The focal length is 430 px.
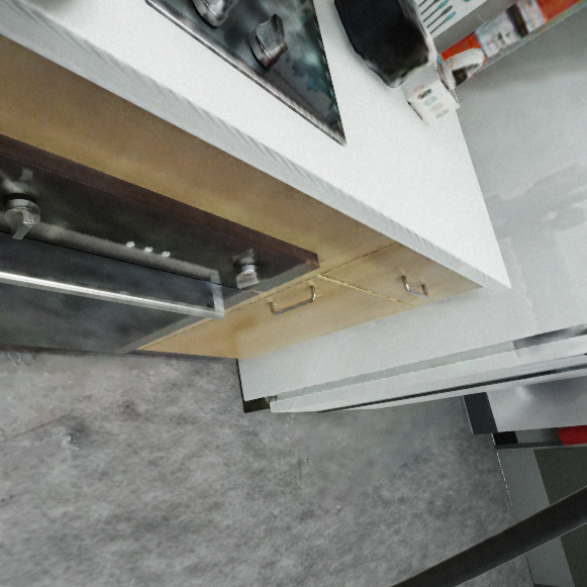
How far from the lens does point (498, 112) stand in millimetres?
1312

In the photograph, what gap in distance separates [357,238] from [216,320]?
41.1cm

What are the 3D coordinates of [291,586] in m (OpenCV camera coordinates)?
(-0.032, 1.050, 1.486)

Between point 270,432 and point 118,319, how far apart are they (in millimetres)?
1037

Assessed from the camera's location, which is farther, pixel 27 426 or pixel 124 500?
pixel 124 500

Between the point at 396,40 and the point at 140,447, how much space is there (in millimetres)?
1076

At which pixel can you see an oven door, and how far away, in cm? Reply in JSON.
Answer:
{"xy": [98, 307], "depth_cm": 71.2}

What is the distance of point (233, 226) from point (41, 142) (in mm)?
277

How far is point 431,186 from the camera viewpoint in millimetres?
886

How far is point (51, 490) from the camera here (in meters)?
0.89

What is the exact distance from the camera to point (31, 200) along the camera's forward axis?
0.40 metres

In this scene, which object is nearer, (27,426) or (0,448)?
(0,448)

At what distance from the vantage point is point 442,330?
127.3 cm

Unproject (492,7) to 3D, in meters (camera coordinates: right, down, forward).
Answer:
(0.395, -0.638, 1.276)

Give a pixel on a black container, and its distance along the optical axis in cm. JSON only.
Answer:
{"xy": [378, 9], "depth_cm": 73.1}

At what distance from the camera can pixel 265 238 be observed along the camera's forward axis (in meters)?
0.66

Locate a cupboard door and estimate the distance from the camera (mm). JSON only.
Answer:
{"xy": [297, 323], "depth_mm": 1181}

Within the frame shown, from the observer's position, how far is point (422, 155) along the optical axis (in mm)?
905

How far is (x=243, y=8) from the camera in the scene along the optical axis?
1.609 feet
